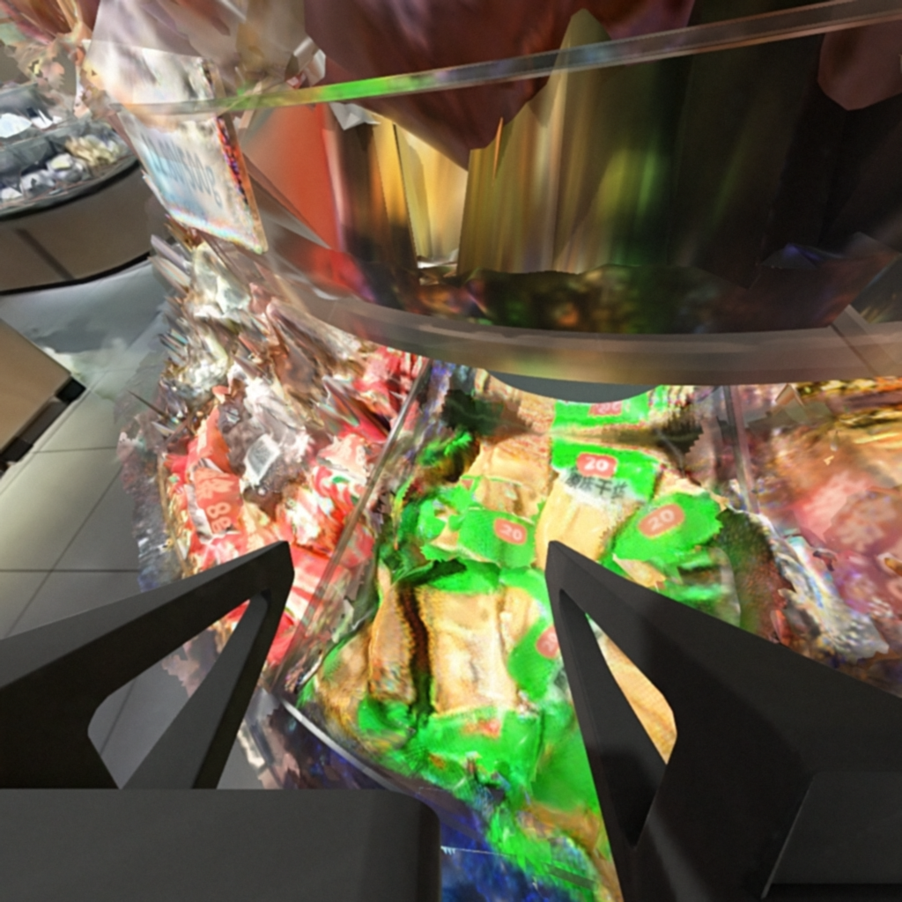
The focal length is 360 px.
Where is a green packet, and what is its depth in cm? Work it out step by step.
Location: (487, 545)
Edge pixels: (477, 560), (484, 508)
Size in pixels = sqrt((484 - 477)^2 + (560 - 508)^2) = 52 px
Physical size: about 3.2 cm
Distance = focal length * physical size / size in pixels = 360 * 3.2 / 52 = 22.2 cm
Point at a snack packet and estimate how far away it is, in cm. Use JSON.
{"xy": [256, 448], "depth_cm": 26.5}
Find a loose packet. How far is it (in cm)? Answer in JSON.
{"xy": [350, 449], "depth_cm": 25.0}
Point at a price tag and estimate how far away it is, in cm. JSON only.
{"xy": [230, 199], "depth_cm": 12.1}
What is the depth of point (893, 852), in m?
0.039
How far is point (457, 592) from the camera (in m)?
0.237
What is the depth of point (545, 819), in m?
0.166
